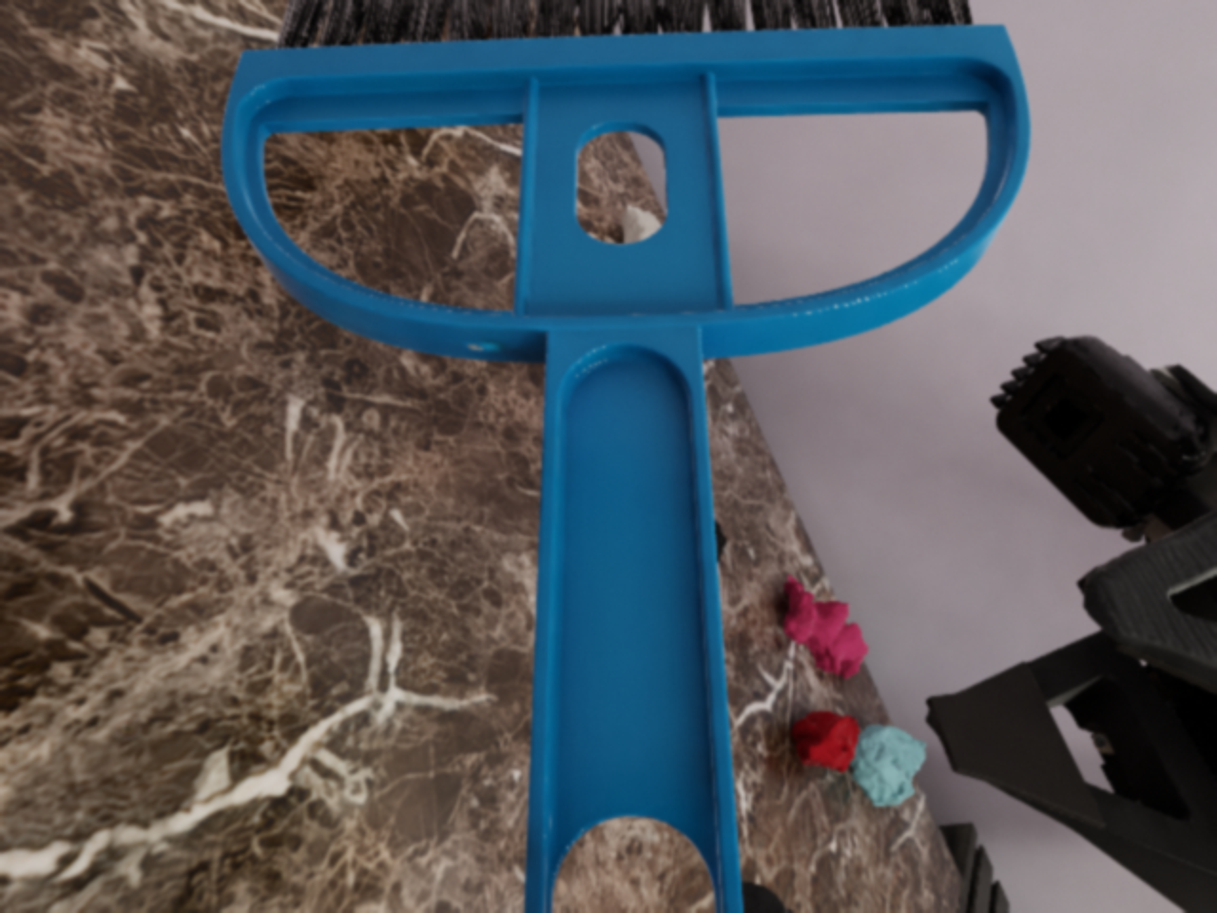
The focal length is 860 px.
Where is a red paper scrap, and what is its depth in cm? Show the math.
Location: (818, 746)
Opposite edges: (791, 732), (855, 745)
Size in the image = √((855 − 791)² + (745 − 732)²) = 65 px
Physical size ≈ 3.5 cm
Distance from the camera = focal length × physical size / size in the image = 860 × 3.5 / 65 = 46.3 cm
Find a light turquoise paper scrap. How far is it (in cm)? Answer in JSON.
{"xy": [885, 782], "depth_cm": 51.2}
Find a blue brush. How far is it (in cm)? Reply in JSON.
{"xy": [632, 377], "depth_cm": 9.9}
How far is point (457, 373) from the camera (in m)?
0.349
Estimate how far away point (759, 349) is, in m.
0.104
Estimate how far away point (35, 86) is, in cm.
24.1
